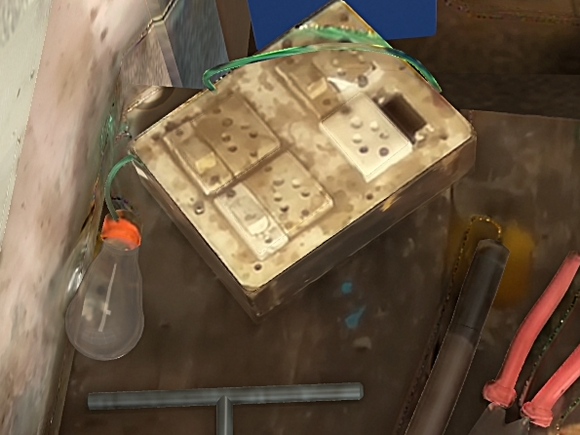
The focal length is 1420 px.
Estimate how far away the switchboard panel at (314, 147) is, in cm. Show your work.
True size ≈ 18.6 cm
Edges: (186, 238), (419, 74)
Apparent size = √((419 − 186)² + (238 − 74)²) = 285 px
Distance from the camera = focal length × true size ÷ apparent size = 1420 × 18.6 ÷ 285 = 92.7 cm
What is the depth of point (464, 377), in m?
0.893
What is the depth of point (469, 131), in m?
0.916
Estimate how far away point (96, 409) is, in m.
0.898
